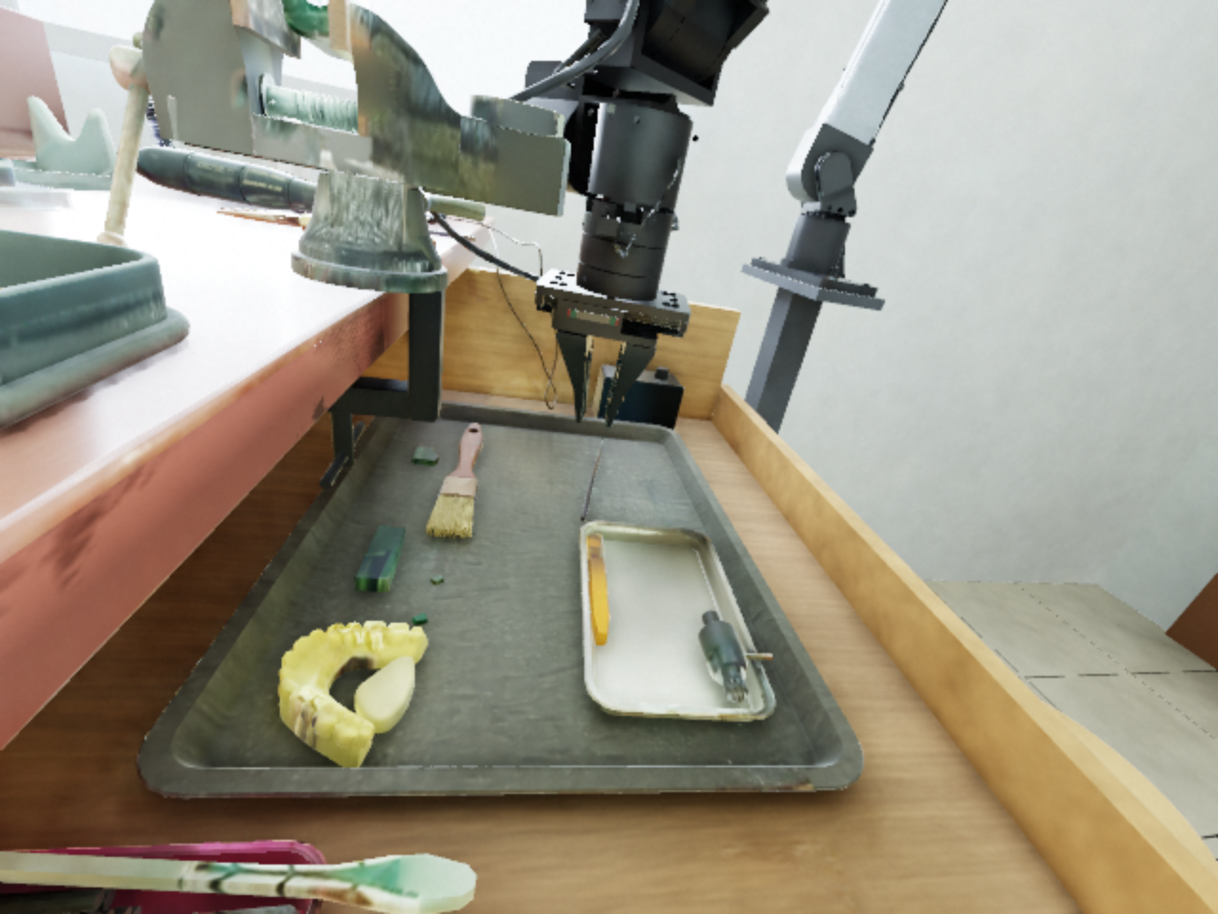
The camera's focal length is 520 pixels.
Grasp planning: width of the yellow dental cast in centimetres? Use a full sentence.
The breadth of the yellow dental cast is about 5.5cm.
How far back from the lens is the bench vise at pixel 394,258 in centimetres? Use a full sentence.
In this image, the depth of the bench vise at pixel 394,258 is roughly 21.8cm.
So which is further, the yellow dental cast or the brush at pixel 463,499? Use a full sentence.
Between the yellow dental cast and the brush at pixel 463,499, the greater distance from the camera belongs to the brush.
